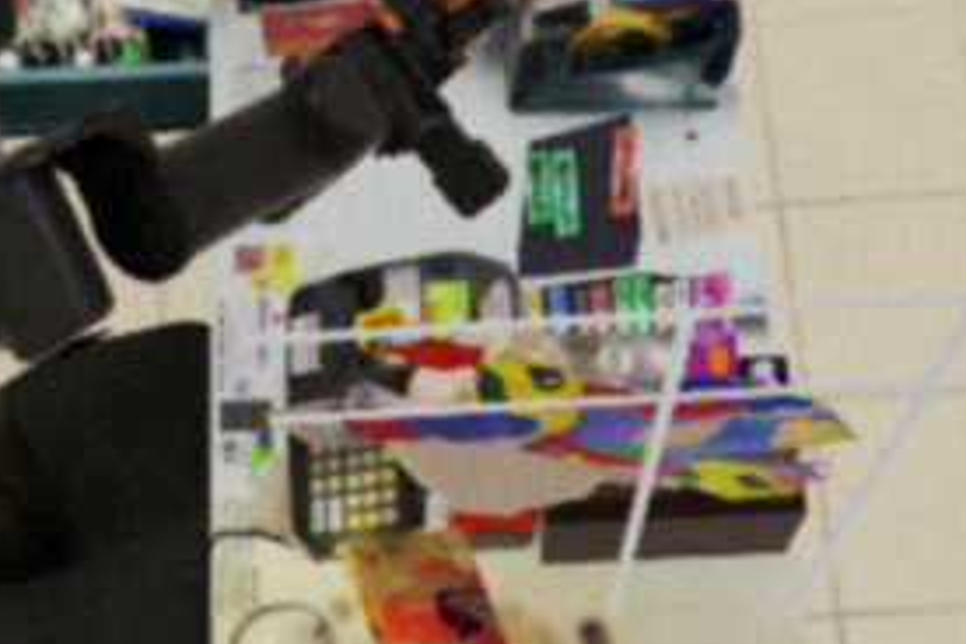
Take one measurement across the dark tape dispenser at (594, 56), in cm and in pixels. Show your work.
Actual span ~ 22.6 cm
Edge pixels: (504, 60), (737, 51)
Span in pixels = sqrt((737 - 504)**2 + (60 - 51)**2) = 233 px
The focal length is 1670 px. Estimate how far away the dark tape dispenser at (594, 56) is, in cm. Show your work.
Depth = focal length * actual span / span in pixels = 1670 * 22.6 / 233 = 162.0 cm
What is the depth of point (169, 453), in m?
2.498
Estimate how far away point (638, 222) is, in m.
1.573
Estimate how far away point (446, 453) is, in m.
1.263
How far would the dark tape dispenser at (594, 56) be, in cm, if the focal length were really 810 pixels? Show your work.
Depth = focal length * actual span / span in pixels = 810 * 22.6 / 233 = 78.6 cm
